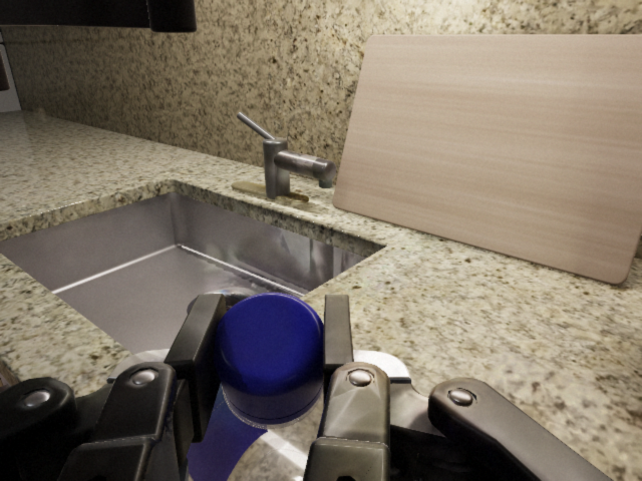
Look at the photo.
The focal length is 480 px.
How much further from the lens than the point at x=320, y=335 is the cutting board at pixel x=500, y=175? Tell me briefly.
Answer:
Approximately 54.5 cm.
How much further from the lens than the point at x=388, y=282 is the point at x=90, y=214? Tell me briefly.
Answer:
Approximately 32.0 cm.
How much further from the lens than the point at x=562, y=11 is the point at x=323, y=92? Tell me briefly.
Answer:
Approximately 29.7 cm.
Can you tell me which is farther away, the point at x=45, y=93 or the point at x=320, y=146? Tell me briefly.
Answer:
The point at x=45, y=93, it's more distant.
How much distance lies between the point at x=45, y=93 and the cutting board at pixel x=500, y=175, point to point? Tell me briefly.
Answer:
Somewhere around 173.5 cm.
